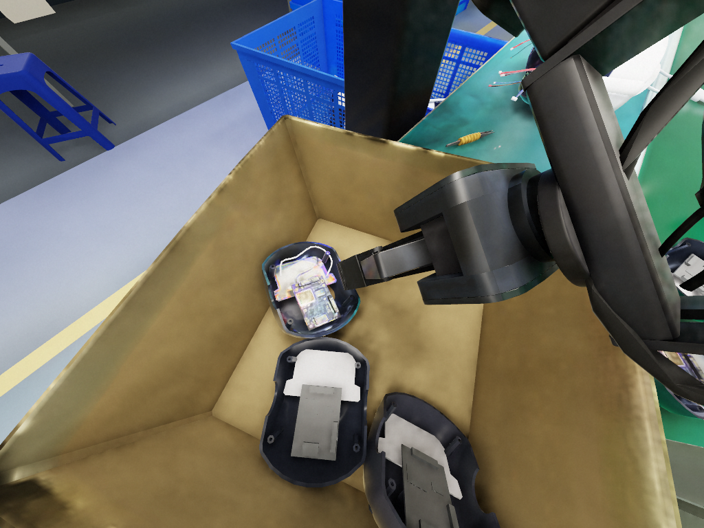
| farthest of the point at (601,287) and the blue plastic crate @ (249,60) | The blue plastic crate @ (249,60). |
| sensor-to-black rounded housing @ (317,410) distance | 19.6 centimeters. |
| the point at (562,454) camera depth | 12.7 centimeters. |
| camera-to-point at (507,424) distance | 17.3 centimeters. |
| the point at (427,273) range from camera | 29.2 centimeters. |
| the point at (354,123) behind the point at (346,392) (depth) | 37.8 centimeters. |
